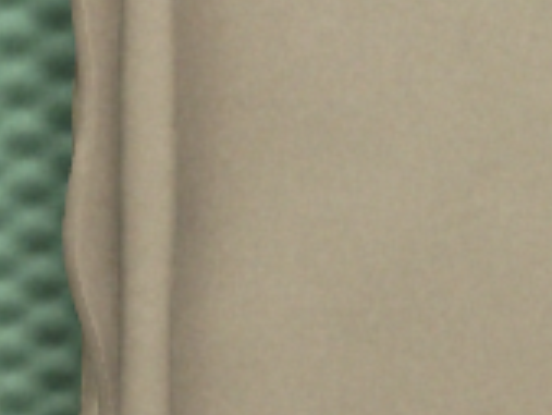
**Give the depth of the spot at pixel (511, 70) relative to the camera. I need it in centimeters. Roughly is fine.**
16 centimeters

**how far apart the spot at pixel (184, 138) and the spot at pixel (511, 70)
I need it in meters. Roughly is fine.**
0.04 meters

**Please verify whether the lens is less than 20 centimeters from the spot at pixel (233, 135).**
yep

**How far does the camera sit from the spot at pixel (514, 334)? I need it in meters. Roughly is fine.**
0.17 meters

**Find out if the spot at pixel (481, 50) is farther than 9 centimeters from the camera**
yep

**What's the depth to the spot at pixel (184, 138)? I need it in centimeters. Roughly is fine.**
16 centimeters

